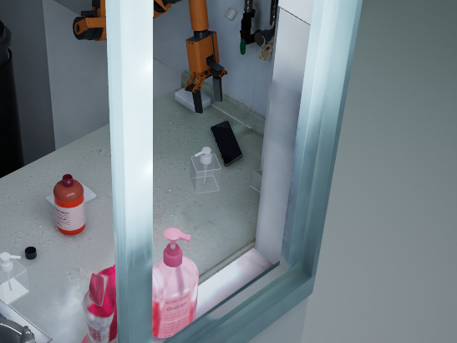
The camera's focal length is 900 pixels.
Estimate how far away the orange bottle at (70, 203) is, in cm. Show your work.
Physical size: about 6.9 cm
Opposite edges: (54, 205), (84, 203)
Size in pixels = sqrt((84 - 54)^2 + (205 - 203)^2) = 30 px
Depth = focal length * physical size / size in pixels = 900 * 6.9 / 30 = 207.0 cm
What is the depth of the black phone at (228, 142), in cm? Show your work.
Physical size: about 5.6 cm
Opposite edges: (217, 147), (236, 139)
Size in pixels = sqrt((236 - 217)^2 + (147 - 139)^2) = 21 px
Depth = focal length * physical size / size in pixels = 900 * 5.6 / 21 = 240.0 cm
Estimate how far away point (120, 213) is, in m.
1.332
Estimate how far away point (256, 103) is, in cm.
241.9
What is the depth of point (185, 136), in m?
2.419
